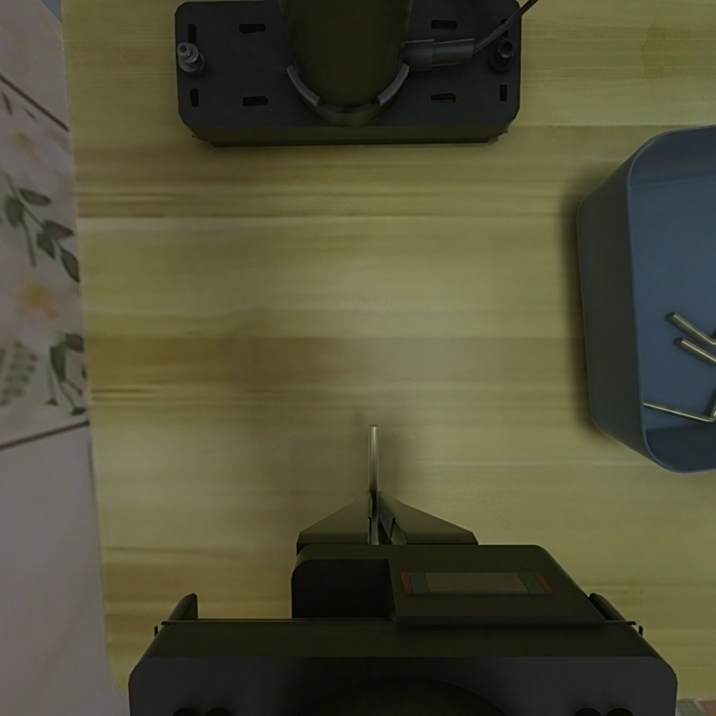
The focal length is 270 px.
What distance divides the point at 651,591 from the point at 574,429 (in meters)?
0.135

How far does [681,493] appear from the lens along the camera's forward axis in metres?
0.193

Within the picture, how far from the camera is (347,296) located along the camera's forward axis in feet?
0.609

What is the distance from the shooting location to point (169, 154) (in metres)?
0.180

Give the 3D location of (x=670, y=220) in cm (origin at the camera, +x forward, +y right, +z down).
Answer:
(17.9, 20.5, -9.0)

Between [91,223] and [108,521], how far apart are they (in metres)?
0.209

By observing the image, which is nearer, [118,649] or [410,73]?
[410,73]

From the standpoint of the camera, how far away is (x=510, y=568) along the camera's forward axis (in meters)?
0.068

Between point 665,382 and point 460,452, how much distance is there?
14.6 cm

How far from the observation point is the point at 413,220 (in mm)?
182

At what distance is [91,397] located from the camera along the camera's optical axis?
0.626 feet

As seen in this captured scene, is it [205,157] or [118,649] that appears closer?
[205,157]

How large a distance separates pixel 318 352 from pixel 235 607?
19.8 cm

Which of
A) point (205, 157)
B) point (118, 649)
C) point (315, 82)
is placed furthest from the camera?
point (118, 649)

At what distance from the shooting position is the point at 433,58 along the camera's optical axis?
0.481 feet

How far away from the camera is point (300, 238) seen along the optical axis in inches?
7.22

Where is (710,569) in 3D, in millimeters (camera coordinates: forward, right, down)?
(197, 254, 153)
